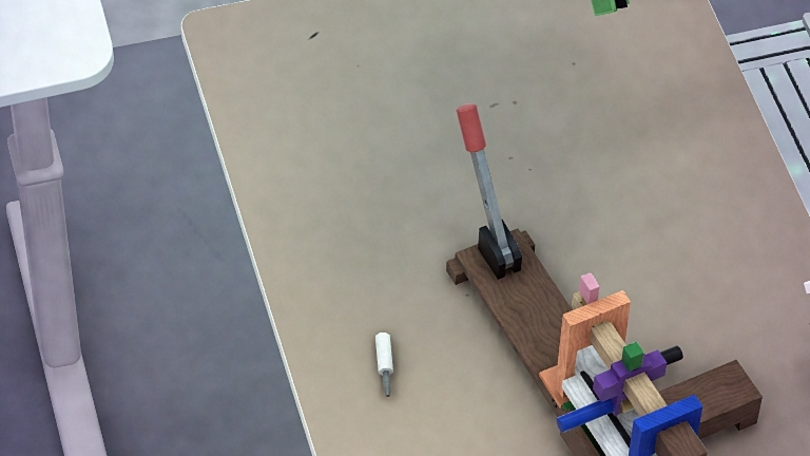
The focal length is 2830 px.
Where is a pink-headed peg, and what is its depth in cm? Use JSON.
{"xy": [591, 289], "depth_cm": 277.6}
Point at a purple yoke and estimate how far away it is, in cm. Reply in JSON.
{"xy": [618, 374], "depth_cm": 274.8}
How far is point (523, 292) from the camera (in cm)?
298.1
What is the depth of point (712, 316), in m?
3.000
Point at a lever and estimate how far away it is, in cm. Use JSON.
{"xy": [476, 132], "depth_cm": 293.5}
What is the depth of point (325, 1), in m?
3.268
